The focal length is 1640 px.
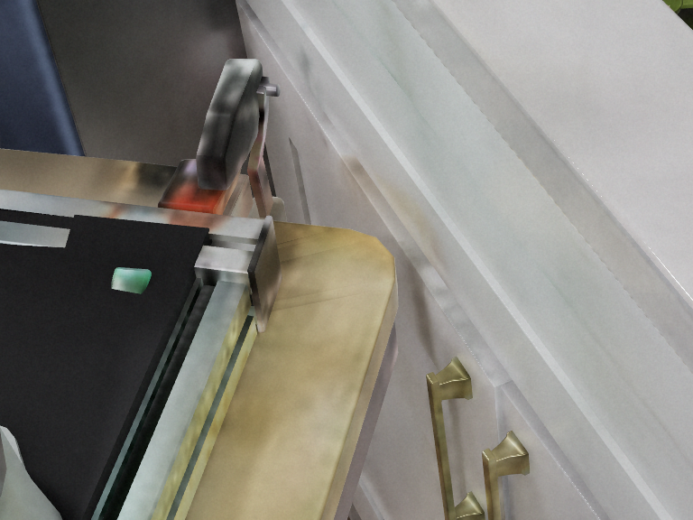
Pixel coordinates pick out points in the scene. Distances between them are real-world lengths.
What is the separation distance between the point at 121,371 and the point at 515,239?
0.658ft

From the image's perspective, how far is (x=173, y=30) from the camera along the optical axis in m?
1.26

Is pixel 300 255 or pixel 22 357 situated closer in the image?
pixel 22 357

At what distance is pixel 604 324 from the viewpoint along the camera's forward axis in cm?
71.5

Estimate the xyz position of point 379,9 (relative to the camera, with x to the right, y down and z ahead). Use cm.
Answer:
(1.7, -13.0, 85.4)

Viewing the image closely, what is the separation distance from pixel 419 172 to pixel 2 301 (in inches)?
9.45

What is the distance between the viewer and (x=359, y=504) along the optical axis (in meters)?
1.48

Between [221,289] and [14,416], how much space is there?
0.12m

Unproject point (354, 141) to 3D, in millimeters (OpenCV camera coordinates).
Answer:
(5, -73, 1011)

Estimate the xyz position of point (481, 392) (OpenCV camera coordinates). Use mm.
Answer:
(76, 74, 920)

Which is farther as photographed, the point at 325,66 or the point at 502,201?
the point at 325,66

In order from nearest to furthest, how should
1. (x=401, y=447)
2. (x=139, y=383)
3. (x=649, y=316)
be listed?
(x=649, y=316)
(x=139, y=383)
(x=401, y=447)

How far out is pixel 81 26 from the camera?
48.07 inches

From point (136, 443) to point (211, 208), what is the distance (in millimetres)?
152

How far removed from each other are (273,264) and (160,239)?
0.201 feet

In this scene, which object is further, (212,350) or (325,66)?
(325,66)

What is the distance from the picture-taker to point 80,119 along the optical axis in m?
1.27

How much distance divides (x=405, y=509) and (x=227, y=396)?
0.50 metres

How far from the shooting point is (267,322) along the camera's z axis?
2.828 feet

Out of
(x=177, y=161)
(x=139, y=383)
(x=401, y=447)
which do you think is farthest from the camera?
(x=177, y=161)

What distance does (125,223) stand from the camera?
86.0 centimetres

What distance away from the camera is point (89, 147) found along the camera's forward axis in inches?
51.01

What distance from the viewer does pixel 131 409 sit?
77.2 centimetres
